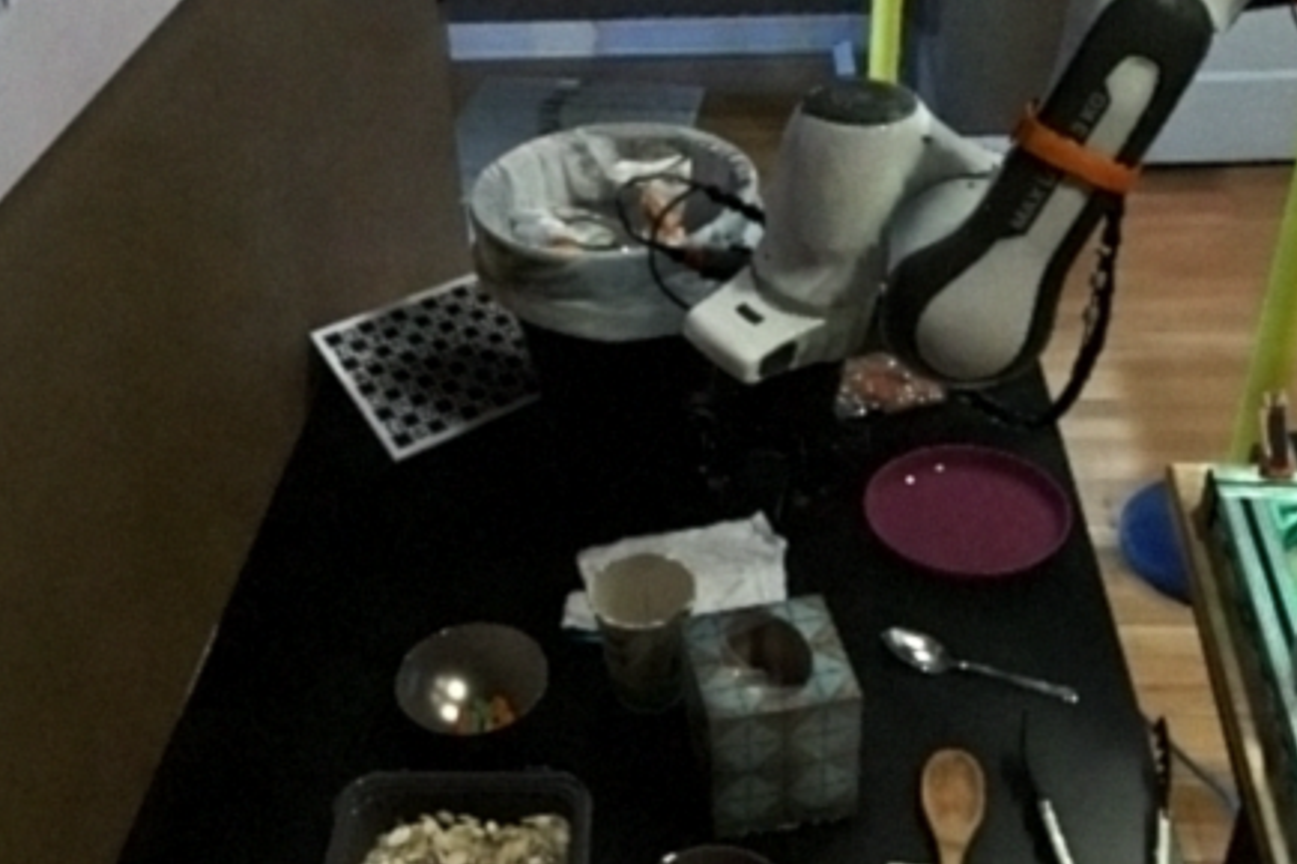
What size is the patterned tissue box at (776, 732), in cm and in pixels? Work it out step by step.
True size ≈ 16.8 cm
Edges: (755, 604), (791, 824)
Apparent size = sqrt((791 - 755)^2 + (824 - 604)^2) = 223 px
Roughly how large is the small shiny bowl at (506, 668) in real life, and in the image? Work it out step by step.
True size ≈ 12.2 cm
Edges: (397, 689), (546, 689)
Apparent size = 546 - 397 = 149 px
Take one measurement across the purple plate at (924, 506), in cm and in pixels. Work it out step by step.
True size ≈ 18.6 cm
Edges: (867, 512), (1069, 512)
Apparent size = 1069 - 867 = 202 px
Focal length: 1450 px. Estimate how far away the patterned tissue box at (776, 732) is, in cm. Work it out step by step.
Depth = focal length * true size / apparent size = 1450 * 16.8 / 223 = 109.2 cm
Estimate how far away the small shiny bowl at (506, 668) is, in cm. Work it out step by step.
Depth = focal length * true size / apparent size = 1450 * 12.2 / 149 = 118.7 cm
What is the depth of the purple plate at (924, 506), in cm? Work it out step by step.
Depth = focal length * true size / apparent size = 1450 * 18.6 / 202 = 133.5 cm
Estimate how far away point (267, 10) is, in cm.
149.1
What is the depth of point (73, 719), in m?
1.070
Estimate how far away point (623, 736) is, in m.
1.190
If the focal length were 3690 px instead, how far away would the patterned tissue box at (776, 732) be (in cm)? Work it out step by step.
Depth = focal length * true size / apparent size = 3690 * 16.8 / 223 = 278.0 cm
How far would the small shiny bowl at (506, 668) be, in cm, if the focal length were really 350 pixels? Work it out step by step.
Depth = focal length * true size / apparent size = 350 * 12.2 / 149 = 28.7 cm
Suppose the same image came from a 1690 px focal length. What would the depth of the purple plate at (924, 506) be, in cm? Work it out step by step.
Depth = focal length * true size / apparent size = 1690 * 18.6 / 202 = 155.6 cm
